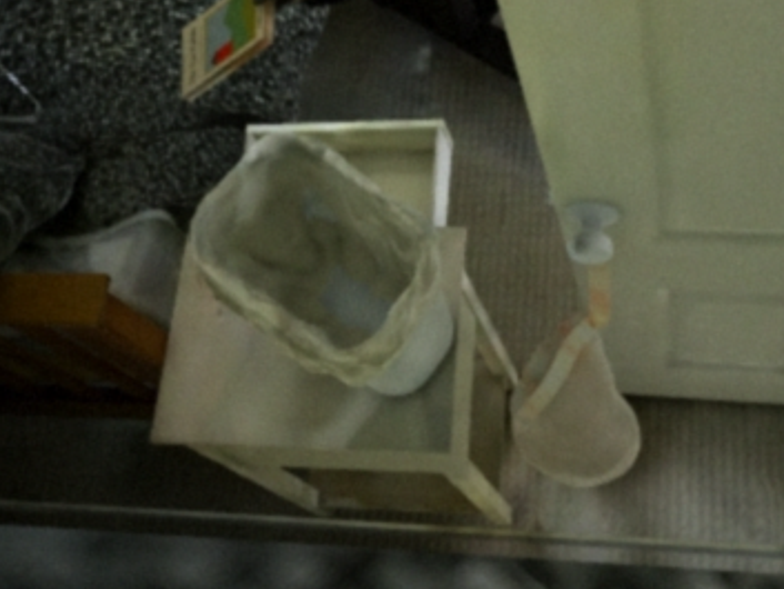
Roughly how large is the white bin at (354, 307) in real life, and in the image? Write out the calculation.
True span ≈ 34.9 cm
Edges: (218, 184), (445, 351)
Span in the image = √((445 − 218)² + (351 − 184)²) = 282 px
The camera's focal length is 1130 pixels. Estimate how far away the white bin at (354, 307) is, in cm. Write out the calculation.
Distance from the camera = focal length × true span ÷ span in the image = 1130 × 34.9 ÷ 282 = 139.8 cm
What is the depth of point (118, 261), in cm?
157.0
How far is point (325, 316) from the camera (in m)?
1.446
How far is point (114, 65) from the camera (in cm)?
168.3
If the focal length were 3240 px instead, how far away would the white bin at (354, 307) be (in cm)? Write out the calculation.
Distance from the camera = focal length × true span ÷ span in the image = 3240 × 34.9 ÷ 282 = 401.0 cm
